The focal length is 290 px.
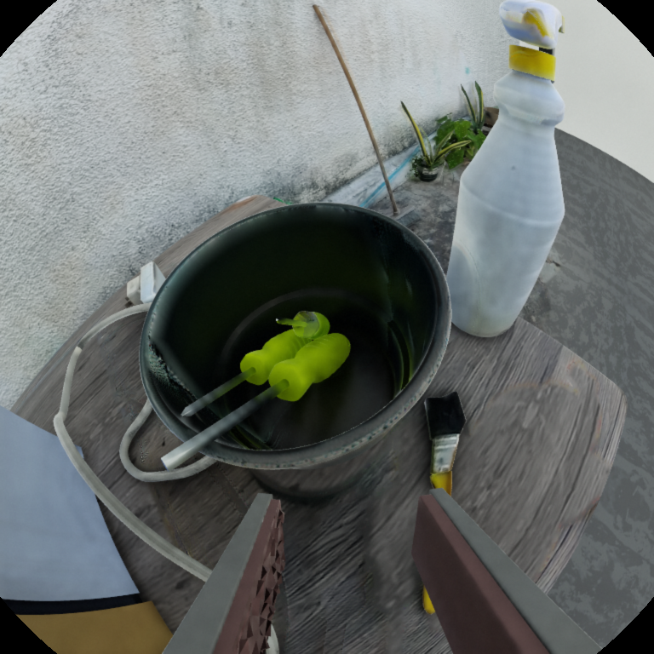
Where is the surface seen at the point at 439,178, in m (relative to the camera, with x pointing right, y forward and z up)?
(0.713, 1.589, 0.939)

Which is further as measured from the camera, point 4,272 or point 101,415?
point 4,272

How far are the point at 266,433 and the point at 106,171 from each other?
0.892 metres

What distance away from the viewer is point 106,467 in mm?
221

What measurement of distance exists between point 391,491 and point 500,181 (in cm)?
22.3

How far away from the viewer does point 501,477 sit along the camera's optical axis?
0.587ft

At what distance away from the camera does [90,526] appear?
15.7 centimetres

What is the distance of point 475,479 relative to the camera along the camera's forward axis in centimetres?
18.3

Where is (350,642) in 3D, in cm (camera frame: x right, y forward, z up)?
(1.7, 12.1, -22.8)

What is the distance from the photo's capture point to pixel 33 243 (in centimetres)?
51.6

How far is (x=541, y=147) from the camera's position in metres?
0.114

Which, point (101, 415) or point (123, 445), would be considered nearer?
point (123, 445)

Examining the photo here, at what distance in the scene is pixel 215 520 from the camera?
7.47 inches

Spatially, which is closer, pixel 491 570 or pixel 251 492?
pixel 491 570

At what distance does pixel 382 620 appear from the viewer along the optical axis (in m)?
0.130

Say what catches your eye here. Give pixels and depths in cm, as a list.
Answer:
- white spray bottle [483, 256]: 18.1 cm
- white power cord [76, 457]: 12.7 cm
- small green screwdriver [305, 324]: 18.0 cm
- snake plant [425, 173]: 155.0 cm
- paint brush [444, 408]: 21.1 cm

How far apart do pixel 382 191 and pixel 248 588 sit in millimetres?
1729

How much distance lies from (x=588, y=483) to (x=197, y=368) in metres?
0.330
